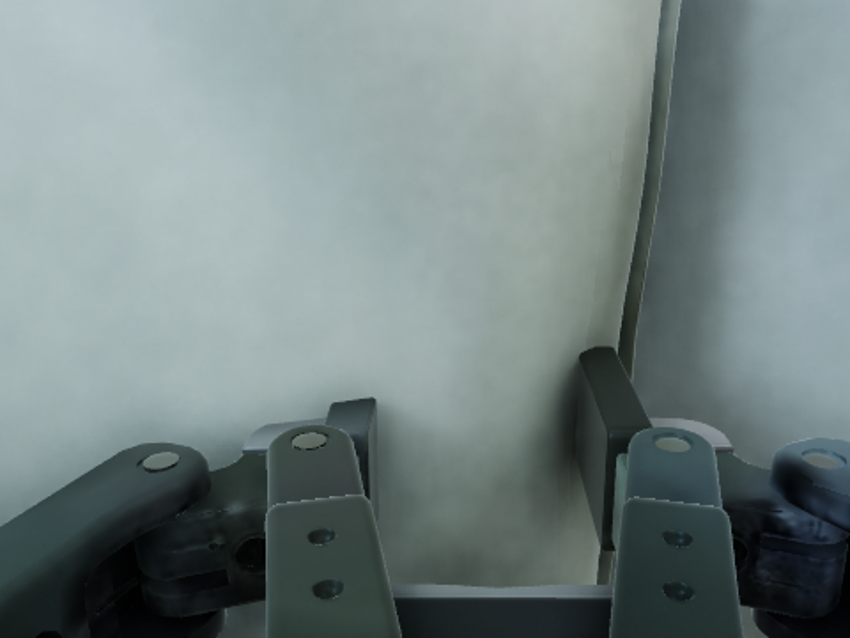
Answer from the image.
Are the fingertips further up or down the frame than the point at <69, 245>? down
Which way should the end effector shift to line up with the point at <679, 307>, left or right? right
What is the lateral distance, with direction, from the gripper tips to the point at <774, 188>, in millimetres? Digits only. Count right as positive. 64
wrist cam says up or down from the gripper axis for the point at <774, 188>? up
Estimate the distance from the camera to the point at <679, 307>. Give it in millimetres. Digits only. 207
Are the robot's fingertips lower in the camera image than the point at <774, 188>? yes
